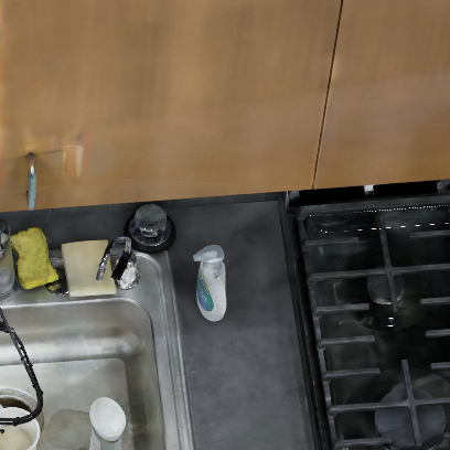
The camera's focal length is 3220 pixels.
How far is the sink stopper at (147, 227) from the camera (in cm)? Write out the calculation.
True span ~ 8.4 cm
Opposite edges: (134, 212), (167, 250)
Span in pixels = sqrt((167 - 134)**2 + (250 - 212)**2) = 50 px
Depth = focal length * true span / span in pixels = 3220 * 8.4 / 50 = 541.0 cm
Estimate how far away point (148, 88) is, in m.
4.312
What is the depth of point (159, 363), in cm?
500.0
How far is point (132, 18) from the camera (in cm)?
416.7
